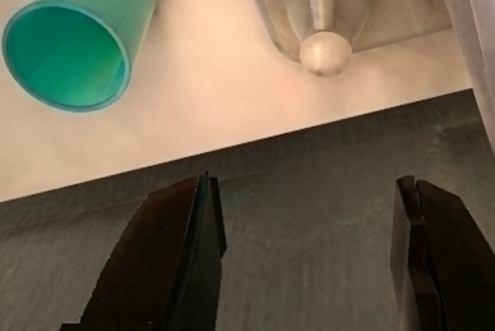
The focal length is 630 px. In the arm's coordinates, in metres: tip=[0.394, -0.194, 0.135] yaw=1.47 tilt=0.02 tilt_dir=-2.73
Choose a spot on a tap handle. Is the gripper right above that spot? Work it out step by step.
Tap handle: pixel (313, 12)
Where the gripper would land: (318, 46)
Error right in the picture ≈ -0.002 m
Error up in the picture ≈ 0.009 m
Picture right, in the arm's axes = (cos(yaw), sin(yaw)) = (cos(1.47), sin(1.47)) = (0.101, 0.995)
Picture up, in the arm's axes = (-sin(yaw), cos(yaw)) = (-0.995, 0.101)
Move = error right × picture right + error up × picture up = -0.002 × (0.101, 0.995) + 0.009 × (-0.995, 0.101) = (-0.009, -0.001) m
New position = tip + move = (0.394, -0.194) + (-0.009, -0.001) = (0.385, -0.195) m
Distance to move = √((-0.009)² + (-0.001)²) = 0.009 m
Lined up (within 0.02 m)? 0.009 < 0.02, so yes
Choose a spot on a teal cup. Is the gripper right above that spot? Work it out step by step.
Teal cup: pixel (77, 49)
Where the gripper would land: (318, 46)
Error right in the picture ≈ -0.091 m
Error up in the picture ≈ -0.019 m
Picture right, in the arm's axes = (cos(yaw), sin(yaw)) = (cos(1.47), sin(1.47)) = (0.101, 0.995)
Picture up, in the arm's axes = (-sin(yaw), cos(yaw)) = (-0.995, 0.101)
Move = error right × picture right + error up × picture up = -0.091 × (0.101, 0.995) + (-0.019) × (-0.995, 0.101) = (0.010, -0.092) m
New position = tip + move = (0.394, -0.194) + (0.010, -0.092) = (0.404, -0.286) m
Distance to move = √(0.010² + (-0.092)²) = 0.093 m
Lined up (within 0.02 m)? 0.093 ≥ 0.02, so no
